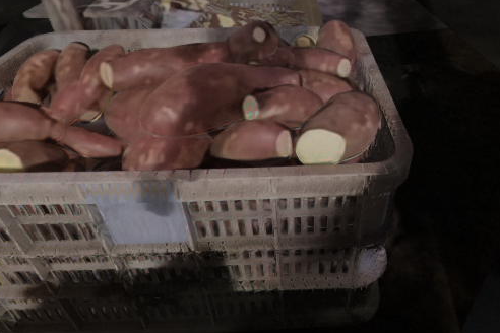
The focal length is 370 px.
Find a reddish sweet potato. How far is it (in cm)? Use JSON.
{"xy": [230, 91], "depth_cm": 36.6}
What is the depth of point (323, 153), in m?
0.34
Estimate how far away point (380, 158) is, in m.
0.43
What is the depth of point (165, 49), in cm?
48.2
